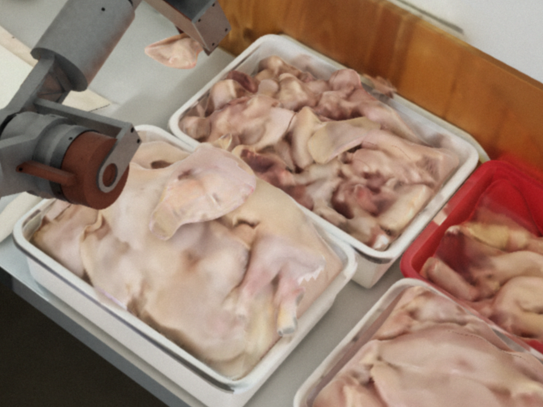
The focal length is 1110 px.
The spot at pixel (345,41) is further than the spot at pixel (149,330) by how much in feet?
Answer:
1.0
How far away does the spot at pixel (401,159) sit from the point where this was shot in feet?
Answer:
5.0
Looking at this photo, what's the depth of the spot at pixel (172,61) in feet?
Answer:
5.1
i need the depth for the spot at pixel (48,246)
[feet]
Answer:
4.6
What is the direct line distance between the spot at pixel (401,159) and the spot at pixel (355,268) in feet?
Answer:
0.6
